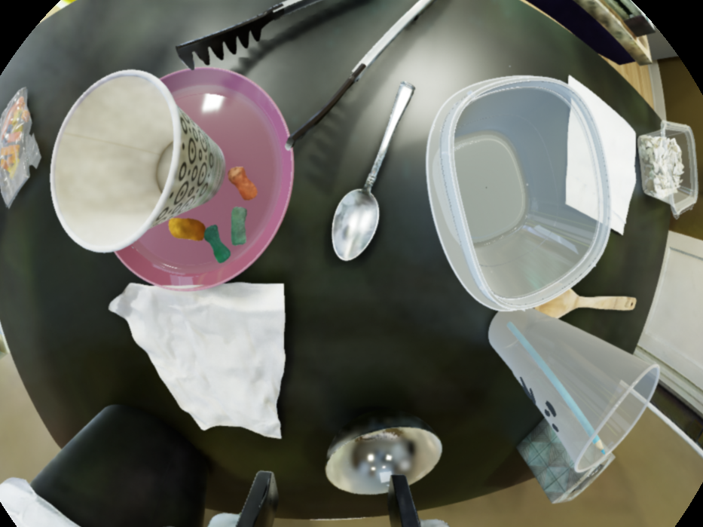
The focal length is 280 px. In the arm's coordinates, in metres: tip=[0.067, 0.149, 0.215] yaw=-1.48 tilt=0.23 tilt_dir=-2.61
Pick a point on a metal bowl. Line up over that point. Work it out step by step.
Metal bowl: at (357, 467)
Going straight down, the gripper lands at: (321, 333)
Error right in the image ≈ 0.033 m
Error up in the image ≈ -0.175 m
Image right, in the arm's axes = (cos(yaw), sin(yaw)) = (cos(-1.48), sin(-1.48)) = (0.091, -0.996)
Image up, in the arm's axes = (-sin(yaw), cos(yaw)) = (0.996, 0.091)
Move = error right * image right + error up * image up = 0.033 * (0.091, -0.996) + (-0.175) * (0.996, 0.091) = (-0.171, -0.049) m
Target = tip + move = (0.067, 0.149) + (-0.171, -0.049) = (-0.104, 0.100) m
Length of the move = sqrt((-0.171)^2 + (-0.049)^2) = 0.178 m
Lined up before the move (within 0.02 m)? 0.178 >= 0.02, so no
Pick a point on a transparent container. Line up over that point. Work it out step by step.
Transparent container: at (488, 237)
Going straight down, the gripper lands at: (321, 333)
Error right in the image ≈ 0.159 m
Error up in the image ≈ 0.089 m
Image right, in the arm's axes = (cos(yaw), sin(yaw)) = (cos(-1.48), sin(-1.48)) = (0.091, -0.996)
Image up, in the arm's axes = (-sin(yaw), cos(yaw)) = (0.996, 0.091)
Move = error right * image right + error up * image up = 0.159 * (0.091, -0.996) + 0.089 * (0.996, 0.091) = (0.103, -0.150) m
Target = tip + move = (0.067, 0.149) + (0.103, -0.150) = (0.170, -0.001) m
Length of the move = sqrt(0.103^2 + (-0.150)^2) = 0.182 m
Lined up before the move (within 0.02 m)? 0.182 >= 0.02, so no
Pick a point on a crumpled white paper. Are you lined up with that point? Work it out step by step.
Crumpled white paper: at (216, 349)
Going straight down, the gripper lands at: (321, 333)
Error right in the image ≈ -0.100 m
Error up in the image ≈ -0.010 m
Image right, in the arm's axes = (cos(yaw), sin(yaw)) = (cos(-1.48), sin(-1.48)) = (0.091, -0.996)
Image up, in the arm's axes = (-sin(yaw), cos(yaw)) = (0.996, 0.091)
Move = error right * image right + error up * image up = -0.100 * (0.091, -0.996) + (-0.010) * (0.996, 0.091) = (-0.019, 0.099) m
Target = tip + move = (0.067, 0.149) + (-0.019, 0.099) = (0.048, 0.248) m
Length of the move = sqrt((-0.019)^2 + 0.099^2) = 0.101 m
Lined up (within 0.02 m)? 0.101 >= 0.02, so no
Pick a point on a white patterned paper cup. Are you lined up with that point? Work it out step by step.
White patterned paper cup: at (157, 167)
Going straight down, the gripper lands at: (321, 333)
Error right in the image ≈ -0.131 m
Error up in the image ≈ 0.158 m
Image right, in the arm's axes = (cos(yaw), sin(yaw)) = (cos(-1.48), sin(-1.48)) = (0.091, -0.996)
Image up, in the arm's axes = (-sin(yaw), cos(yaw)) = (0.996, 0.091)
Move = error right * image right + error up * image up = -0.131 * (0.091, -0.996) + 0.158 * (0.996, 0.091) = (0.145, 0.145) m
Target = tip + move = (0.067, 0.149) + (0.145, 0.145) = (0.212, 0.294) m
Length of the move = sqrt(0.145^2 + 0.145^2) = 0.205 m
Lined up (within 0.02 m)? 0.205 >= 0.02, so no
